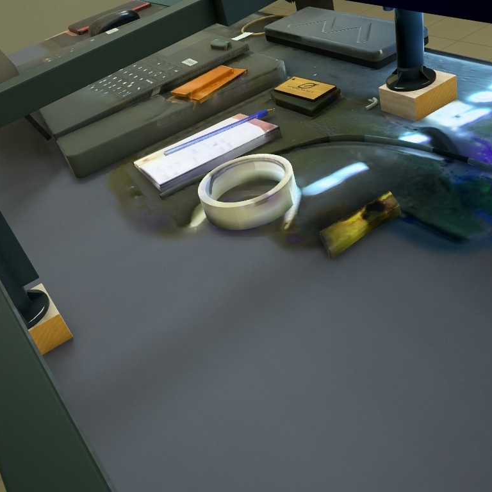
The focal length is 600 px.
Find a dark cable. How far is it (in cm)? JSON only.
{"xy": [388, 141], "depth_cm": 57.8}
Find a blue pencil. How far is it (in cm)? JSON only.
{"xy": [266, 113], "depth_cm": 69.0}
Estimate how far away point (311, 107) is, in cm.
66.8
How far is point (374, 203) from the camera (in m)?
0.49
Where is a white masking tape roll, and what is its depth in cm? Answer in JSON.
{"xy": [211, 184], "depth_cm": 56.8}
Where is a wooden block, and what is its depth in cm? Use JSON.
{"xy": [409, 100], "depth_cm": 59.6}
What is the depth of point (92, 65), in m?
0.42
